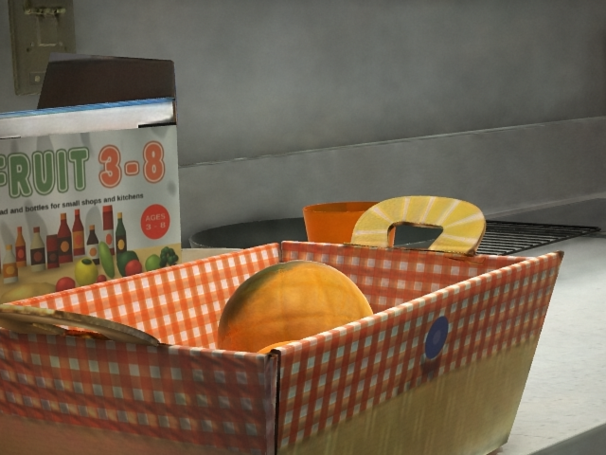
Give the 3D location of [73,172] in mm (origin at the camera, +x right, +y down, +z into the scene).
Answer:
(-155, -37, 977)

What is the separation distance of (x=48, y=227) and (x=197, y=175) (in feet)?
1.549

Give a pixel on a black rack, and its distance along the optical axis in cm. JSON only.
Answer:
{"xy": [511, 252], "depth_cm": 144.3}

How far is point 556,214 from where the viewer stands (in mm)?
1727

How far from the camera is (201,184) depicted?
1.437 metres

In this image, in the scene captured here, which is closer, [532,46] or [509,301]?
[509,301]

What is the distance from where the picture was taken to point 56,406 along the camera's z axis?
61.9 centimetres

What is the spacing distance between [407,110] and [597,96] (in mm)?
424

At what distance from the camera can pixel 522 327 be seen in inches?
29.05

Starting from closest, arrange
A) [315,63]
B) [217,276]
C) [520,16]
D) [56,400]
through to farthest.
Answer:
[56,400], [217,276], [315,63], [520,16]

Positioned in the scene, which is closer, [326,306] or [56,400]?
[56,400]

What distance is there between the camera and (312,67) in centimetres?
157.0

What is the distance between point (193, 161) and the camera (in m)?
1.447

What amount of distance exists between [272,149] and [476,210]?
0.731 meters

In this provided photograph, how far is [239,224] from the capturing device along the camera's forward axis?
147.4 cm

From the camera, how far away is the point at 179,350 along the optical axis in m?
0.566

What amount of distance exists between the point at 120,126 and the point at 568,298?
419 mm

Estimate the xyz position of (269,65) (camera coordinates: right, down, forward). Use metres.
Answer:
(-0.035, -0.169, 1.520)
